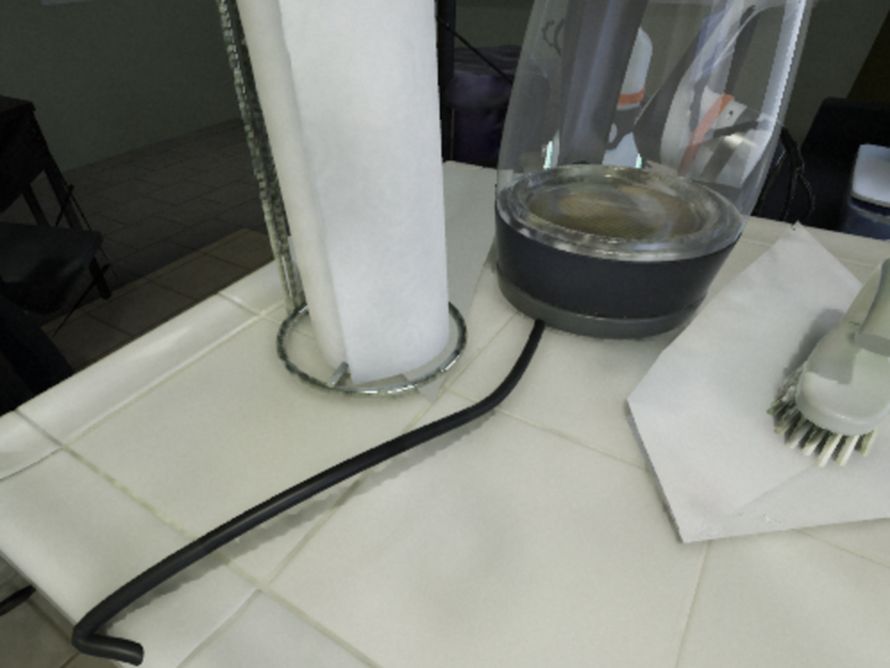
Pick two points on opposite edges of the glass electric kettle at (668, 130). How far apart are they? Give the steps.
Real span: about 14.6 cm
Opposite edges: (511, 91), (773, 156)
Span in the image = sqrt((773 - 511)^2 + (156 - 91)^2) = 270 px
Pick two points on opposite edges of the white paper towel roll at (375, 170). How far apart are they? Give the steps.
Real span: about 8.3 cm
Opposite edges: (277, 175), (441, 167)
Span in the image = sqrt((441 - 277)^2 + (175 - 167)^2) = 164 px
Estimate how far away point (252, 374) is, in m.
0.335
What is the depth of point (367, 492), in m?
0.262
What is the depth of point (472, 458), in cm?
27.8
